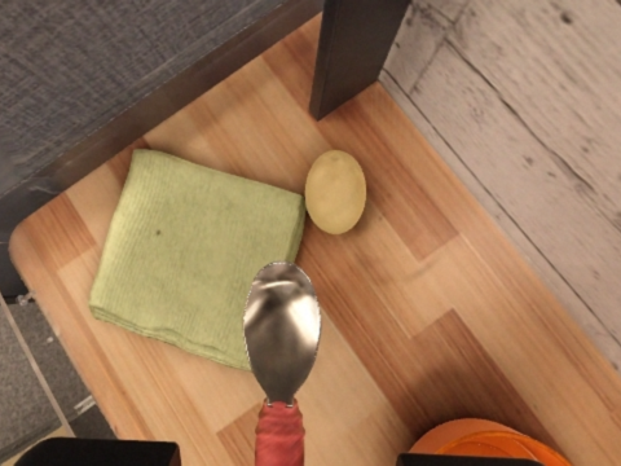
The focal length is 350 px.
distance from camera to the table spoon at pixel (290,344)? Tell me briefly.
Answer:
Estimated at 0.14m.
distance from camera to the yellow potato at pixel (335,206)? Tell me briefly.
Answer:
Estimated at 0.18m.
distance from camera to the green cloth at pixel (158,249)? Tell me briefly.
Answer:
Estimated at 0.20m.
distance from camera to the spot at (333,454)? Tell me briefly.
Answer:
Estimated at 0.20m.
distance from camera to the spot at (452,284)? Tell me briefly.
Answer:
Estimated at 0.21m.
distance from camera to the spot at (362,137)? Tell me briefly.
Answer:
Estimated at 0.22m.
